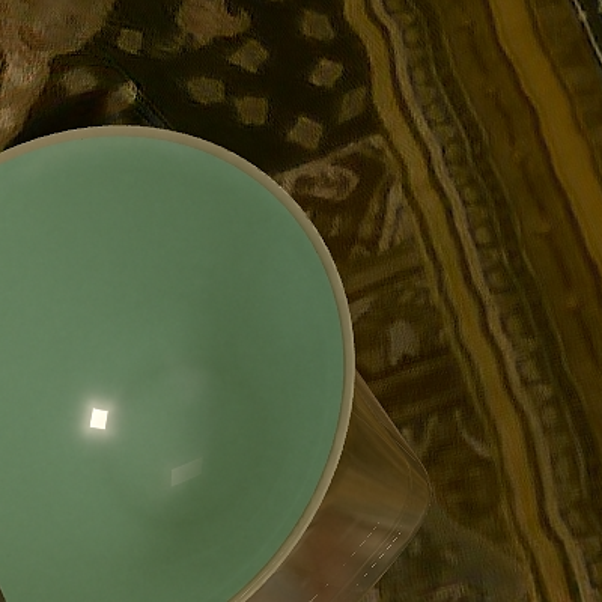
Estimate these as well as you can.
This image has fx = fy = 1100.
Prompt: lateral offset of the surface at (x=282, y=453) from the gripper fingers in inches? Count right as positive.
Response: -0.9

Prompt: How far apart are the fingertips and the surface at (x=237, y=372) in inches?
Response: 3.7

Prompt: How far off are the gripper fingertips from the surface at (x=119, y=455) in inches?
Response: 4.0

